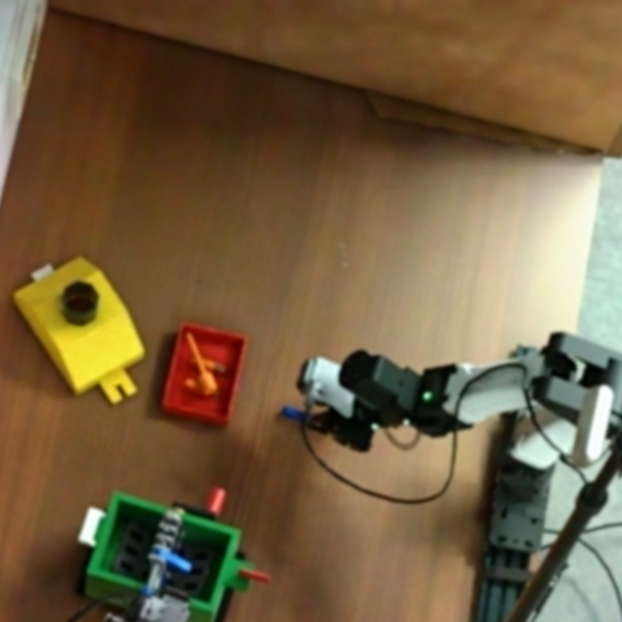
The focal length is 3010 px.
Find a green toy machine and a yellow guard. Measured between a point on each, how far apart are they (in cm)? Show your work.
Green toy machine: at (178, 527), depth ≈ 383.2 cm
Yellow guard: at (106, 347), depth ≈ 397.9 cm
Gap across the image ≈ 25.4 cm
Depth gap = 397.9 - 383.2 = 14.7 cm
Distance = √(gap across the image² + depth gap²) = √(25.4² + 14.7²) = 29.3 cm
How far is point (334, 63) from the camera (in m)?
4.151
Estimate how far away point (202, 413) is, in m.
3.983
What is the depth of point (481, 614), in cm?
394.5
